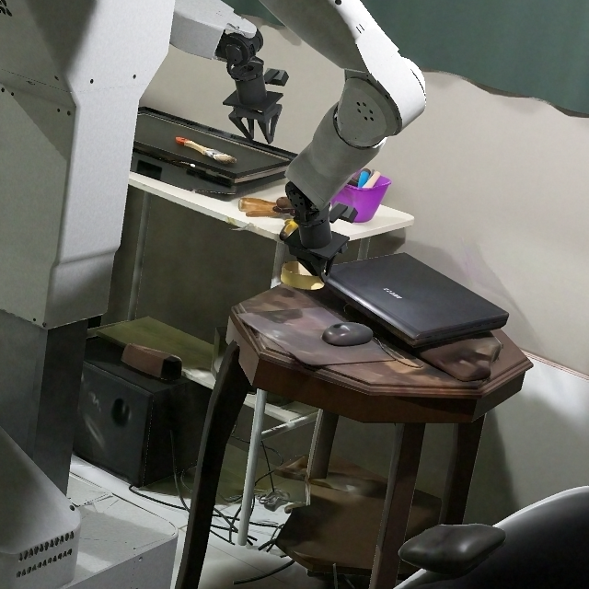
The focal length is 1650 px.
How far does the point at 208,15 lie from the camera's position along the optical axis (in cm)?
314.3

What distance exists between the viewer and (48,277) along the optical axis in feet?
9.057

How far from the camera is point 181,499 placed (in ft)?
11.890

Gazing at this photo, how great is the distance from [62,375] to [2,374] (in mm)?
105

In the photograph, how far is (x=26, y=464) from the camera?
109.62 inches

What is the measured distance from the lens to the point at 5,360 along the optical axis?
113.48 inches

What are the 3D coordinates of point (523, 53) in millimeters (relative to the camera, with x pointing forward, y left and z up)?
(3338, -462, 486)

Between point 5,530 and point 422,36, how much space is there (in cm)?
142.0

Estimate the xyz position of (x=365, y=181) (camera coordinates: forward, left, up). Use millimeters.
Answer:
(3433, -148, 234)

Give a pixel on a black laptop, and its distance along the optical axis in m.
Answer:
(416, 316), 3.070 m

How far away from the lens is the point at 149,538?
9.776 feet

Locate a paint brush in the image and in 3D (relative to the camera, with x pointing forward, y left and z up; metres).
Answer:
[202,149], at (3.501, 0.196, 0.307)

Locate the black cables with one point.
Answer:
[279,500]

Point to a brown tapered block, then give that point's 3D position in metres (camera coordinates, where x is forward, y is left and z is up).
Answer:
(150,363), at (3.712, 0.323, -0.156)

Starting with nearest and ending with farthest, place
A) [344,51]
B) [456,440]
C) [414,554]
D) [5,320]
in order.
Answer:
1. [344,51]
2. [414,554]
3. [5,320]
4. [456,440]

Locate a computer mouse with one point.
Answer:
(352, 332)

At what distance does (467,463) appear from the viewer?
3.269 m

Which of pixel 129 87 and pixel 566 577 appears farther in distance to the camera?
pixel 129 87

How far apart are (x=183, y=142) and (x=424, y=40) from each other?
0.555 meters

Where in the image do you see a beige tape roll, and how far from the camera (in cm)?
(297, 274), 304.1 cm

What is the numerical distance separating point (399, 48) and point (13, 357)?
45.28 inches

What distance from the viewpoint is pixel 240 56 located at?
3168 mm

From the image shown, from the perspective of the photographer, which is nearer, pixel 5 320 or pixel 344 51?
pixel 344 51
